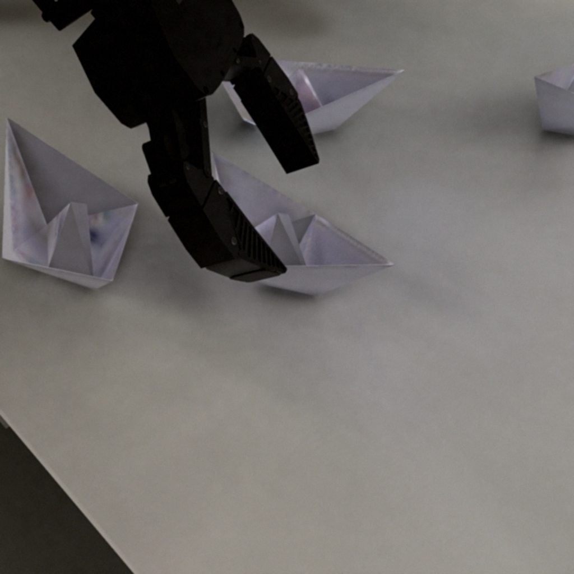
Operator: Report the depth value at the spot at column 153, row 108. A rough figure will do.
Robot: Its depth is about 33 centimeters.
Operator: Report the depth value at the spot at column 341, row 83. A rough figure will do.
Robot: Its depth is about 57 centimeters.
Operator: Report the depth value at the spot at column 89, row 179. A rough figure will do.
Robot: Its depth is about 47 centimeters.
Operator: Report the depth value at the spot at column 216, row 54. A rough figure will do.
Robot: Its depth is about 34 centimeters.
